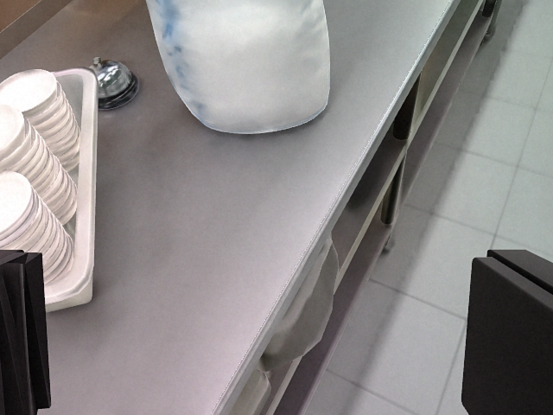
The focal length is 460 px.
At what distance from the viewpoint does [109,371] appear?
458 mm

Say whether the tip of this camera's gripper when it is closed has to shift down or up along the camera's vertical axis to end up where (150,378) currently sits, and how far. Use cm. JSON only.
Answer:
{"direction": "down", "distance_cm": 14.4}

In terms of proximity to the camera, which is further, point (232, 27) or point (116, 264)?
point (116, 264)

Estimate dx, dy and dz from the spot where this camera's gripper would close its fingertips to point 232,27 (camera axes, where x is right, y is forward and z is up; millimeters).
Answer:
(-42, 400, 208)

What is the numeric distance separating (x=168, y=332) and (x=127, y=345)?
0.043 meters

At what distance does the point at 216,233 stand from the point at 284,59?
21.2 cm

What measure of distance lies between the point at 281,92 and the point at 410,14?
319 millimetres

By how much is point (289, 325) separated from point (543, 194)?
118.7 cm

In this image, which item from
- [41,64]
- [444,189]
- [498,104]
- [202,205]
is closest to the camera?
[202,205]

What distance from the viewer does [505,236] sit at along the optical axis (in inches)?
56.30

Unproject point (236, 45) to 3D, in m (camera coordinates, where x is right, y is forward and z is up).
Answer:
(-0.043, 0.494, 0.173)

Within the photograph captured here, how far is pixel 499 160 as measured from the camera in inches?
62.79

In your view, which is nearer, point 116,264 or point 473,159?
point 116,264

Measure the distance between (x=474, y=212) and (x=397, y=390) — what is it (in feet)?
2.058

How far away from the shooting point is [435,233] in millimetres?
1462

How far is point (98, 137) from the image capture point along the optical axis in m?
0.647

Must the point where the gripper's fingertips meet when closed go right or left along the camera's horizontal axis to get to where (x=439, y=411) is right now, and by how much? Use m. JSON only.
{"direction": "right", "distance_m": 0.417}

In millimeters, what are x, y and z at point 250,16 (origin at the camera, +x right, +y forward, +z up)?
(-27, 471, 194)

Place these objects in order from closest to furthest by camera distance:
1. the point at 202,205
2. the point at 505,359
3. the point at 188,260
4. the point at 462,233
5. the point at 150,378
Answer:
1. the point at 505,359
2. the point at 150,378
3. the point at 188,260
4. the point at 202,205
5. the point at 462,233

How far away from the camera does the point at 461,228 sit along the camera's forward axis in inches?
57.57

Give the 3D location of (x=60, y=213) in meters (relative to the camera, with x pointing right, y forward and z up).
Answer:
(-0.237, 0.509, -0.007)

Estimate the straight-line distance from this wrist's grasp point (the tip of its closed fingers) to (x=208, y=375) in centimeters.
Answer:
39.6

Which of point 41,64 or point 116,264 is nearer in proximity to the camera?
point 116,264

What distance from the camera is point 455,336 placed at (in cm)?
127.6

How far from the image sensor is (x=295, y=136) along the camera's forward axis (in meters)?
0.608

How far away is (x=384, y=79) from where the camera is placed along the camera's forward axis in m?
0.651

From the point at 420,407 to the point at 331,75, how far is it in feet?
3.016
